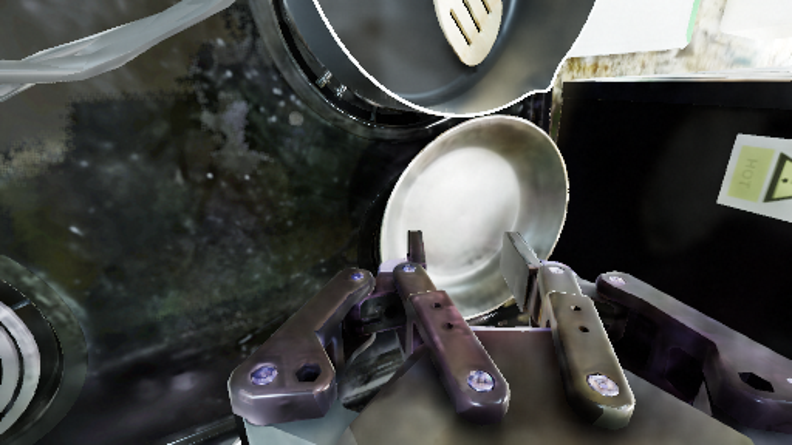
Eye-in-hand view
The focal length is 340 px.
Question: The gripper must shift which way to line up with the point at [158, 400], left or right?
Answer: left

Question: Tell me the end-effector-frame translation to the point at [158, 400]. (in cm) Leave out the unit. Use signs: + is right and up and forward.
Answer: [-26.1, -20.2, 7.7]

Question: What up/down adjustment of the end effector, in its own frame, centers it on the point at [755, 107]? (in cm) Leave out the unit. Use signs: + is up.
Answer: 6.2

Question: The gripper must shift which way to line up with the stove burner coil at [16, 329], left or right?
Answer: left

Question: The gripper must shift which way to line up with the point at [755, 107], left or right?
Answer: right

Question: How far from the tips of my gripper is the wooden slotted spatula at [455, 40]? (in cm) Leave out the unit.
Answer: 18.4

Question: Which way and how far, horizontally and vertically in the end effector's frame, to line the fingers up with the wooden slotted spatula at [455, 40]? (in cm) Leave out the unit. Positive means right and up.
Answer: [1.1, 11.1]

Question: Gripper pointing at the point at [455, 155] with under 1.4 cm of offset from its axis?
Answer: no

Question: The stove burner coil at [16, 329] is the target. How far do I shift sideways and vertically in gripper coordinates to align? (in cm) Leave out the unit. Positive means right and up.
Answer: [-31.1, -8.9]

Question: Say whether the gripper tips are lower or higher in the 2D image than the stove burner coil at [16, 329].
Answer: higher

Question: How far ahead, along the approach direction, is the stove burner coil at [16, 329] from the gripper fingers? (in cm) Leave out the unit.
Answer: 3.9

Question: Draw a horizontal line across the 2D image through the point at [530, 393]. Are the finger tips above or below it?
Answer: above

